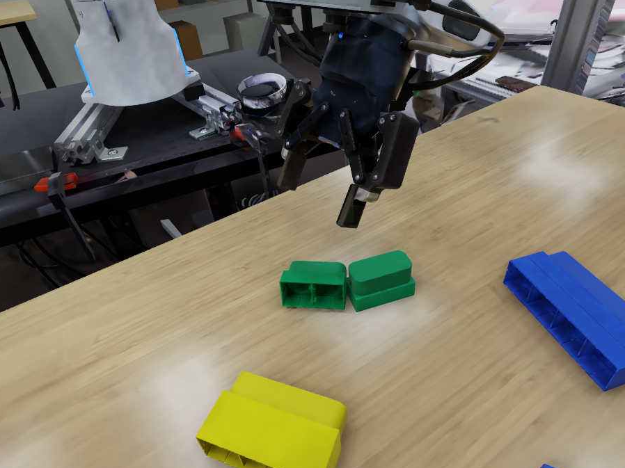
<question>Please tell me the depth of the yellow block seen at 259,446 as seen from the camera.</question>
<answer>About 0.282 metres.</answer>
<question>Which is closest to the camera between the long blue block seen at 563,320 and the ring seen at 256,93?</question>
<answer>The long blue block.</answer>
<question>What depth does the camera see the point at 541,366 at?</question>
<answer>About 0.341 metres.</answer>
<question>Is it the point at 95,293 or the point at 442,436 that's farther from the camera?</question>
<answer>The point at 95,293.</answer>
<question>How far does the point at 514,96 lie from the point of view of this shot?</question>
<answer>About 0.765 metres.</answer>
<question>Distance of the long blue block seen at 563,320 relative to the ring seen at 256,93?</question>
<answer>About 0.592 metres.</answer>
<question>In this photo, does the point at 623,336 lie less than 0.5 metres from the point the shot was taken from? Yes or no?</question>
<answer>Yes.</answer>
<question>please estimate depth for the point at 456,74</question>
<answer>About 0.344 metres.</answer>
